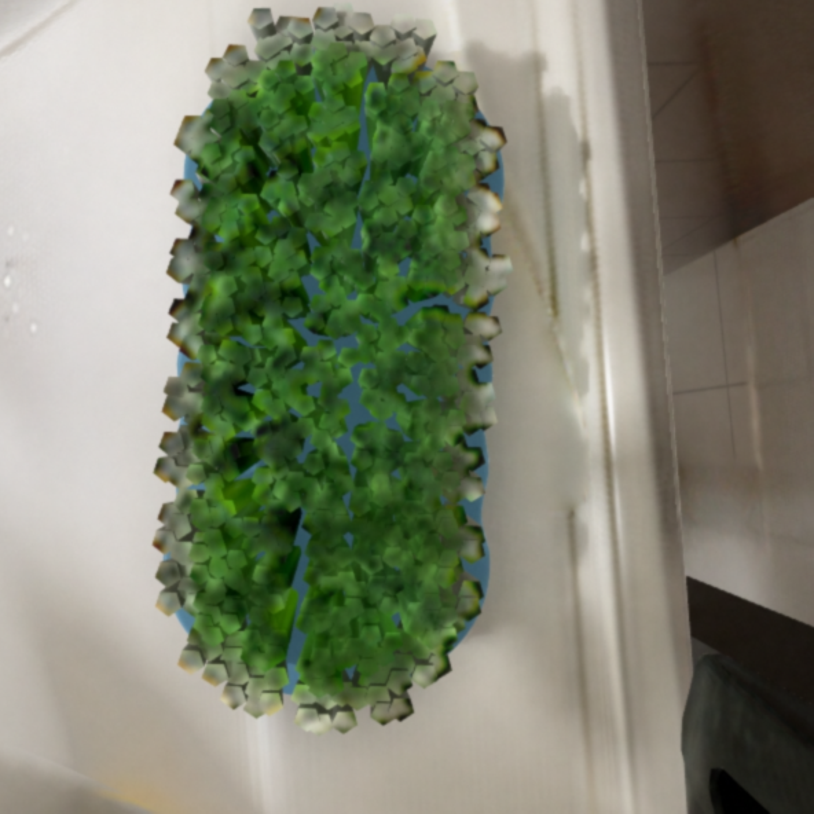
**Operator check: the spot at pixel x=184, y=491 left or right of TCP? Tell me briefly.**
My answer: left.

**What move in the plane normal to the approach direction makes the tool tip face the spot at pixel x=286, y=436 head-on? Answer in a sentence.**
Shift it 0 cm left and 1 cm up.

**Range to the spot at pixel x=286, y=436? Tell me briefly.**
13 cm, roughly.

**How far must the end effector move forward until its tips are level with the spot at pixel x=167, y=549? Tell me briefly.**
Close to 5 cm.

